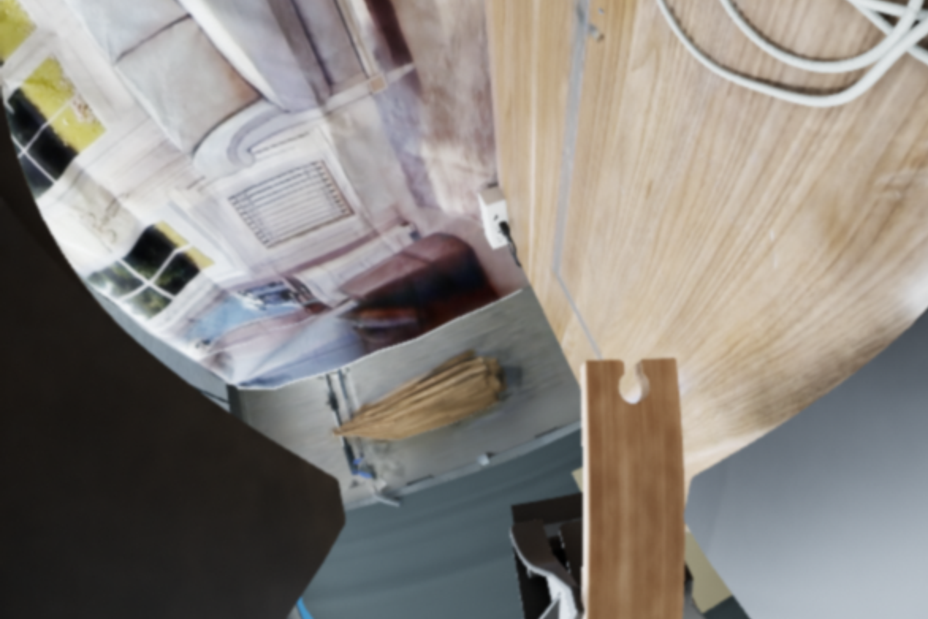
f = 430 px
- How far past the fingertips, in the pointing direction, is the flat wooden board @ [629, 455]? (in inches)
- about 2.7 inches
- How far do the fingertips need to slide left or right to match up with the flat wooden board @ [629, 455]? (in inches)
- 1.8 inches right
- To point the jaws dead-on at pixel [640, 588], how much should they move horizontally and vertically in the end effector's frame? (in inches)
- 1.9 inches right, 2.9 inches down
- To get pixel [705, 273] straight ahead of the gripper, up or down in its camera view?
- up
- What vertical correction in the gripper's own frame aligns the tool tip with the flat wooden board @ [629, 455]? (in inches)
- 1.0 inches down
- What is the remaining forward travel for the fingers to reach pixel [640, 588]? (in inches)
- about 1.7 inches
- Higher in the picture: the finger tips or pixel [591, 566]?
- the finger tips
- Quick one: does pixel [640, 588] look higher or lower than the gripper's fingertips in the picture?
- lower
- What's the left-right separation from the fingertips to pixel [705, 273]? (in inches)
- 5.9 inches right
